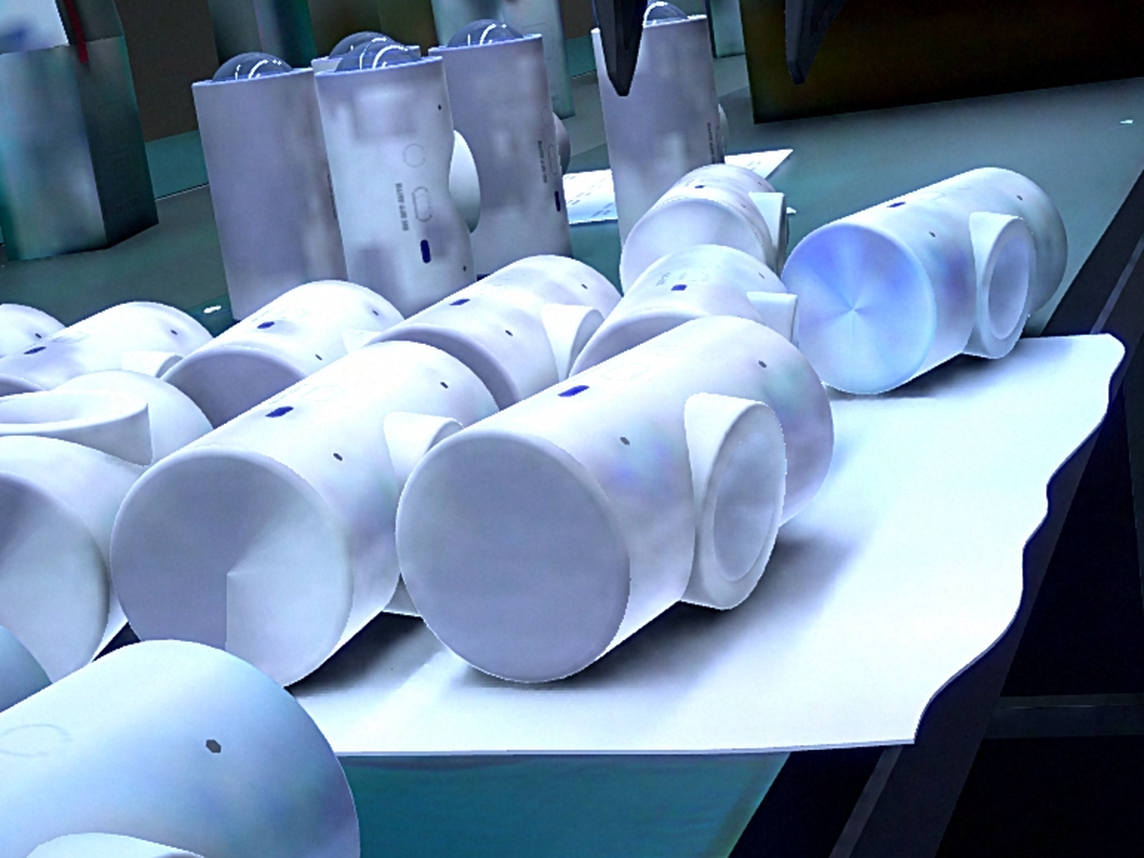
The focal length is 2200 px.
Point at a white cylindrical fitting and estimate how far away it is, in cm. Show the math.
Pixel: (897, 285)
Edge pixels: (901, 197), (954, 356)
Apparent size = √((954 - 901)² + (356 - 197)²) = 168 px
Physical size ≈ 4.7 cm
Distance from the camera = focal length · physical size / apparent size = 2200 · 4.7 / 168 = 61.5 cm
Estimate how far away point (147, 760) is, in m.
0.254
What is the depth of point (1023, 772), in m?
2.246
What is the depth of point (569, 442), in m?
0.385
